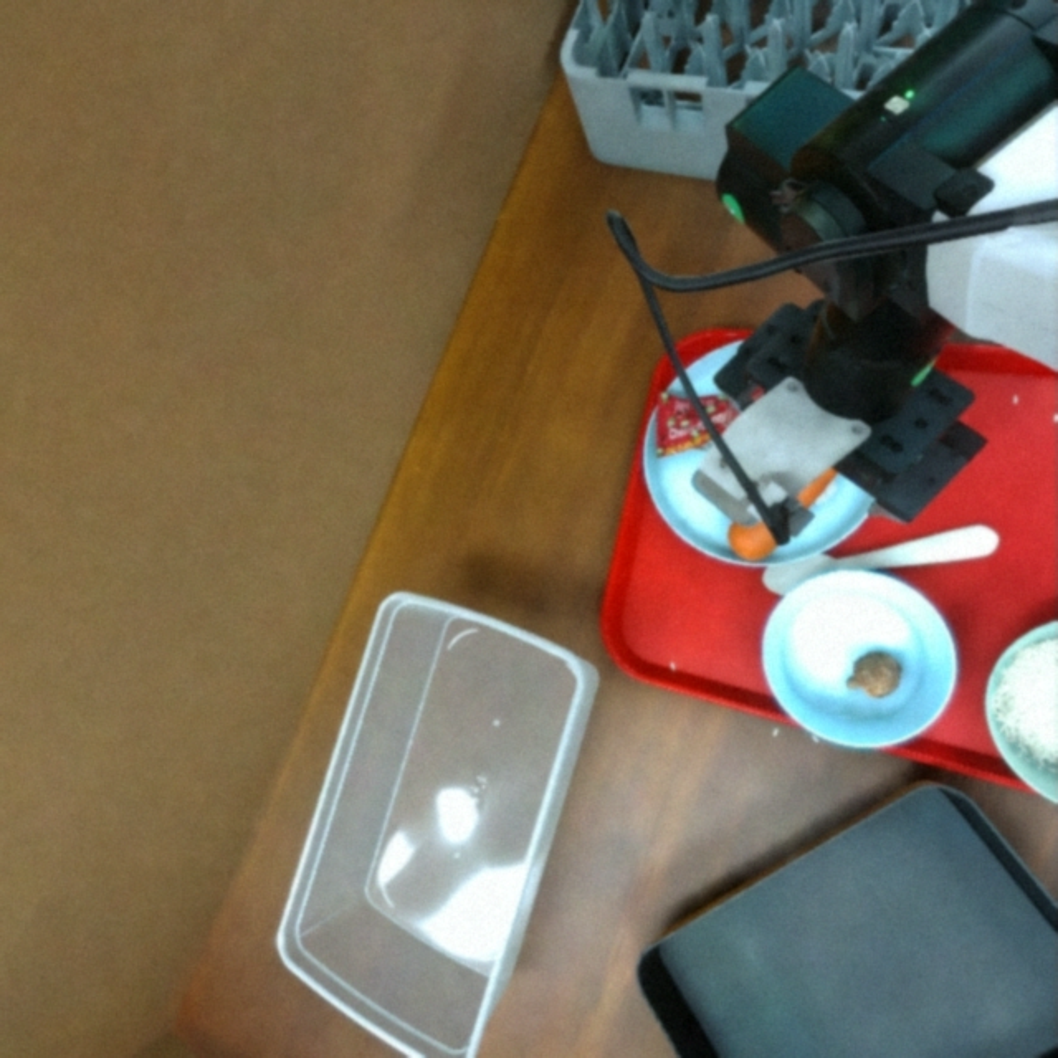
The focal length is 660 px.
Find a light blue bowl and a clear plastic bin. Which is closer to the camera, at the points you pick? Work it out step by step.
Light blue bowl: at (812, 663), depth ≈ 50.2 cm
Clear plastic bin: at (432, 771), depth ≈ 60.8 cm
Comparison: 50.2 < 60.8
Closer: light blue bowl
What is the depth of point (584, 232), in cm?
63.5
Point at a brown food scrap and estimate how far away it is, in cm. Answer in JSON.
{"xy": [868, 675], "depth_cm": 46.2}
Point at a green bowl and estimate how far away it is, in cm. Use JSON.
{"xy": [1032, 772], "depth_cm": 42.8}
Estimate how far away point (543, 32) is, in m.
0.635
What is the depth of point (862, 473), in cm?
35.2
